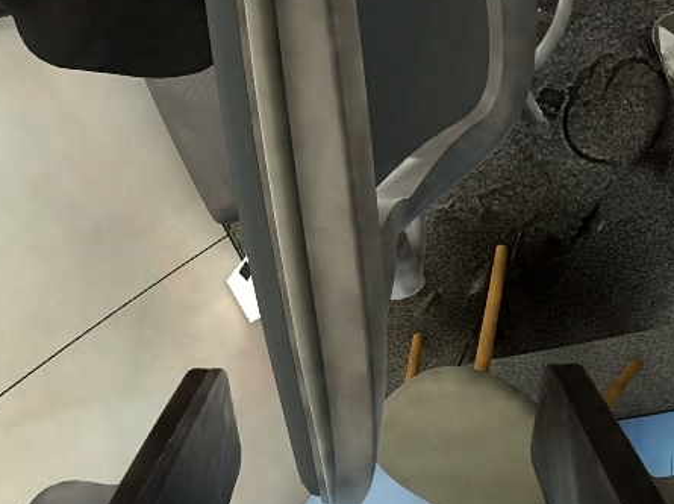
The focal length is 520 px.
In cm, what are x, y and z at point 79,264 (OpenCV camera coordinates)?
(-73.0, 3.9, 135.1)

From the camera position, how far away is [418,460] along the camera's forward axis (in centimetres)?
109.5

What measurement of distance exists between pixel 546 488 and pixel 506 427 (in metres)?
0.949

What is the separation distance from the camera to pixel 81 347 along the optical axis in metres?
1.296

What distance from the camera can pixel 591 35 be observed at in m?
0.957

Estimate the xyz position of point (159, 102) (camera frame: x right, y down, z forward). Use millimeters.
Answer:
(-239, -197, 647)

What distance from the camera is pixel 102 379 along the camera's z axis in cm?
132.0

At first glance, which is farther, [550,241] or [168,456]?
[550,241]

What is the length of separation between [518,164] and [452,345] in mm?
613

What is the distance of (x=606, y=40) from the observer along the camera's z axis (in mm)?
944

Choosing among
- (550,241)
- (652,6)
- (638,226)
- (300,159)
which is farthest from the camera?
(550,241)

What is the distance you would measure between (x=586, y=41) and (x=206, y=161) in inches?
33.41

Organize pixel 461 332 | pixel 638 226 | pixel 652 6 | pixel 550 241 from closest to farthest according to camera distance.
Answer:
pixel 652 6
pixel 638 226
pixel 550 241
pixel 461 332

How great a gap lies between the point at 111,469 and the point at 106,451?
2.06 inches

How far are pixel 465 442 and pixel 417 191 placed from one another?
86.3 centimetres

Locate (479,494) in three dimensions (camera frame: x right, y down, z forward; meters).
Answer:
(0.312, 0.555, 1.063)

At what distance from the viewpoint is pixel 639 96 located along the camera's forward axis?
3.146ft

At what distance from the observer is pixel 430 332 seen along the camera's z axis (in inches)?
60.80

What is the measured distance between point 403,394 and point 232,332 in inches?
32.85

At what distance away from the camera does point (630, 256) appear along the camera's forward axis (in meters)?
1.127

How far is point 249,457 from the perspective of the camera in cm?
162.1

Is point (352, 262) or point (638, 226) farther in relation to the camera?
point (638, 226)

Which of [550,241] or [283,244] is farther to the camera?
[550,241]
